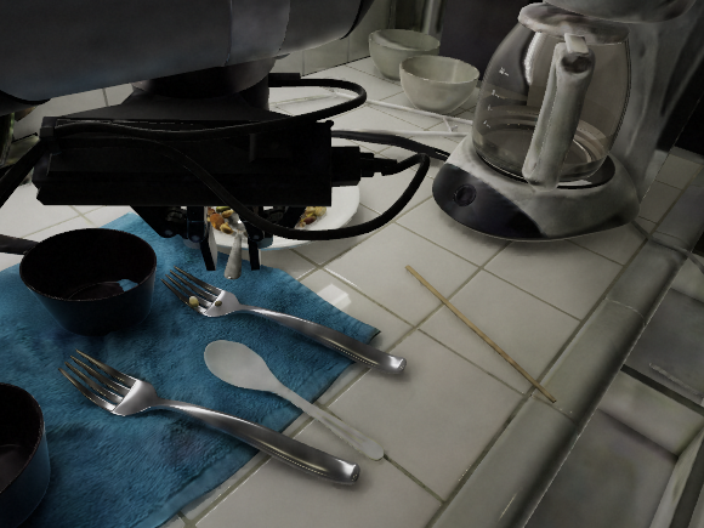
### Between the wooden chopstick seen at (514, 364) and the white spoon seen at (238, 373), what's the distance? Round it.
about 21cm

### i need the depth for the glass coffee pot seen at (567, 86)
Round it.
about 42cm

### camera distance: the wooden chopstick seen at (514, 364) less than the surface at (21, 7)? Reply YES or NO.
NO

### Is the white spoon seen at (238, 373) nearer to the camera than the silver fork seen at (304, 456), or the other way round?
the silver fork

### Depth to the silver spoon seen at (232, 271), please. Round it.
about 44cm

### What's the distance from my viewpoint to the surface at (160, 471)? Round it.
about 32cm

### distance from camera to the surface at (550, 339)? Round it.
about 44cm

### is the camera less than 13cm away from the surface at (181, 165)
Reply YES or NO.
NO

